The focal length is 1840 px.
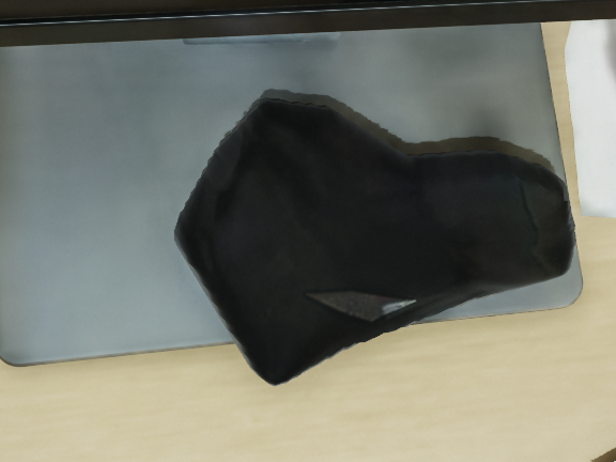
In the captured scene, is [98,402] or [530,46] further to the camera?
[530,46]

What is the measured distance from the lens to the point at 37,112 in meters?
0.81

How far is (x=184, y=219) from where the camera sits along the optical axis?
0.77m

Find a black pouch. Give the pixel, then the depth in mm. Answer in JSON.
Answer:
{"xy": [333, 206], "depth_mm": 727}

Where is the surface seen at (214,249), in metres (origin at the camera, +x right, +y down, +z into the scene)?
(-0.038, 0.008, 0.749)

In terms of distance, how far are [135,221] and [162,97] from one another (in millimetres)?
60

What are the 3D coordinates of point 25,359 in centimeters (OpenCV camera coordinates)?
(-11.8, 5.4, 76.9)

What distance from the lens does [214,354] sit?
77.6cm

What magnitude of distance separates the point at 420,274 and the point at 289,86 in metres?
0.12

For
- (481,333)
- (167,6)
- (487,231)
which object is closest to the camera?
(167,6)

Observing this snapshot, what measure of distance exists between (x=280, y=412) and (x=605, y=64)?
8.47 inches

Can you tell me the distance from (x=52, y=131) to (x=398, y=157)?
0.16 m

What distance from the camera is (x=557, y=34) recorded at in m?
0.83

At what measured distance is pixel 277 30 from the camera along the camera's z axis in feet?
2.12

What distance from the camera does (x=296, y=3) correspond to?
63.3 cm

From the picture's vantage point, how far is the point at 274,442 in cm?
76.3

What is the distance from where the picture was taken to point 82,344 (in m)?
0.77

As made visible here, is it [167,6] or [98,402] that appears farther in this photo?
[98,402]
